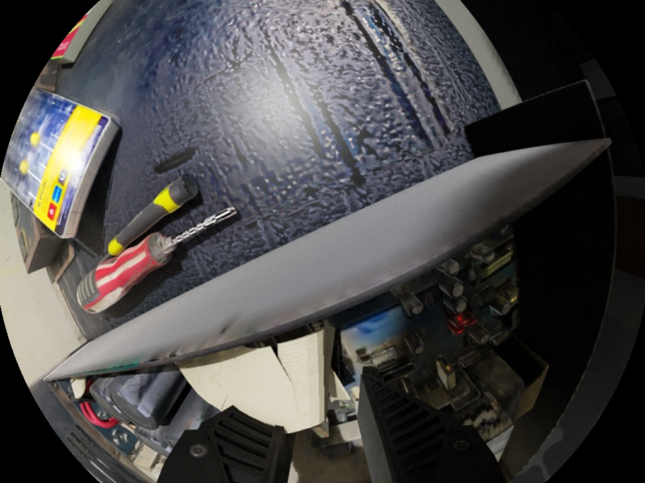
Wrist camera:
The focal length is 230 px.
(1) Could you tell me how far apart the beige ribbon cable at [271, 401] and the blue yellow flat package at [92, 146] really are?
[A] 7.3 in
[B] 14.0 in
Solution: [A] 7.3 in
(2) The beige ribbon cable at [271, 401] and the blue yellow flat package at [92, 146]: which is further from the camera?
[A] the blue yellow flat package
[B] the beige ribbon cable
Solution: [A] the blue yellow flat package
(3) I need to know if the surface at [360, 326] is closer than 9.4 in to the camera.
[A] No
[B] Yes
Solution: [B] Yes
